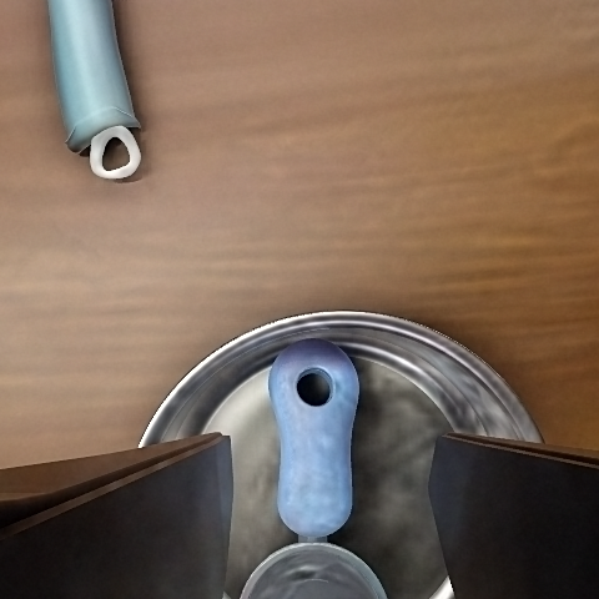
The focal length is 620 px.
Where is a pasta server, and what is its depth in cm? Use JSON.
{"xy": [87, 61], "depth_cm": 15.9}
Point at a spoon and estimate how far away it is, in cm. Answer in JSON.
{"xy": [303, 575], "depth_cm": 15.8}
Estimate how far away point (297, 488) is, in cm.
14.3
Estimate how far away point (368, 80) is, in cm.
16.9
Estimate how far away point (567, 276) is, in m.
0.166
